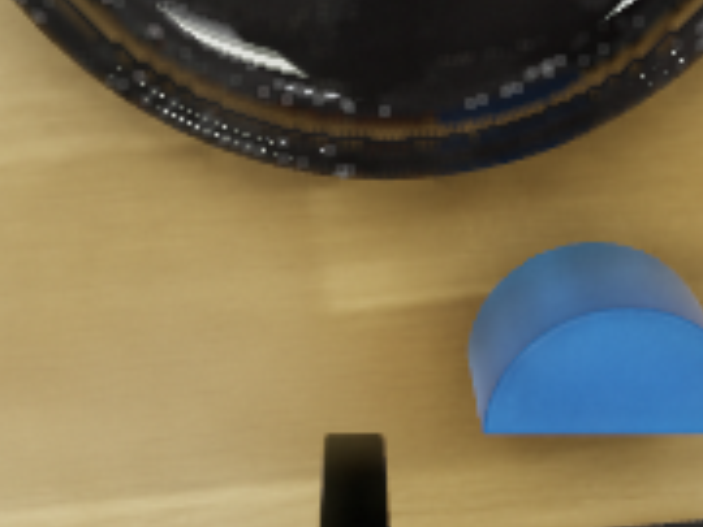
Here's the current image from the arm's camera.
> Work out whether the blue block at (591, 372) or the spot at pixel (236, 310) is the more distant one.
That's the spot at pixel (236, 310).
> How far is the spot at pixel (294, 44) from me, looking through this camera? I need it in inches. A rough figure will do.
That's 7 in.
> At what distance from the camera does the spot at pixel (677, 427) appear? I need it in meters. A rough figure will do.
0.18 m from the camera.
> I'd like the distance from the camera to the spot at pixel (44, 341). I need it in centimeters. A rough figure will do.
Roughly 21 cm from the viewpoint.
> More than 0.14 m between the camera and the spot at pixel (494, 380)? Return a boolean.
true
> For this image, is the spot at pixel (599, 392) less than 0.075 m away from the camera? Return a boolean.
false
